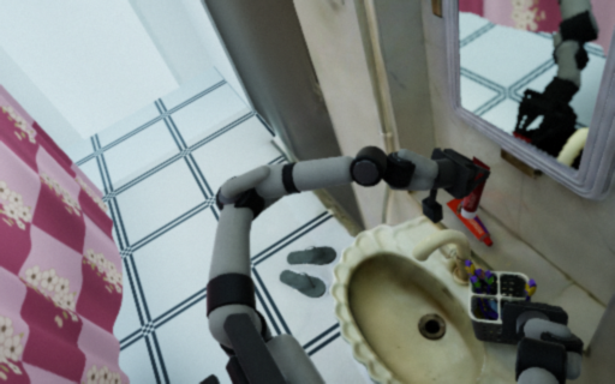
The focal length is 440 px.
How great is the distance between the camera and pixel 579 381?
973mm

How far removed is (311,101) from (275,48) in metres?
0.270

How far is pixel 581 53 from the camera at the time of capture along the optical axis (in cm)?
62.8

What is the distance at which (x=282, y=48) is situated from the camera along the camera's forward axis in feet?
5.582

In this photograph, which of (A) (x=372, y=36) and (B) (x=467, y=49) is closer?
(B) (x=467, y=49)

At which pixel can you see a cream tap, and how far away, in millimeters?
(441, 238), 923 millimeters

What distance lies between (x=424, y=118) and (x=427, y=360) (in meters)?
0.618

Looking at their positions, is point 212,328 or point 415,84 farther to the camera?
point 415,84

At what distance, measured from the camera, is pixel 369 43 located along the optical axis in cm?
93.4

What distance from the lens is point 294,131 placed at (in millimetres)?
2392

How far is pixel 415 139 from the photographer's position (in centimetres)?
115.6

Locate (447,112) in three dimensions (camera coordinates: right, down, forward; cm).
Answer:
(33.4, -19.1, 105.7)

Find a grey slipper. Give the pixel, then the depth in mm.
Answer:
[294, 280], 2214 mm

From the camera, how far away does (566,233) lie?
2.971 feet

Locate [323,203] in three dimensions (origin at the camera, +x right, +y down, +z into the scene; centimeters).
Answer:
(9.2, 6.5, 250.8)

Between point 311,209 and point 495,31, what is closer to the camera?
point 495,31

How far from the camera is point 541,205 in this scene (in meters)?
0.930

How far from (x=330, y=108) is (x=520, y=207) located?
0.713m

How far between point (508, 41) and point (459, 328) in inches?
28.09
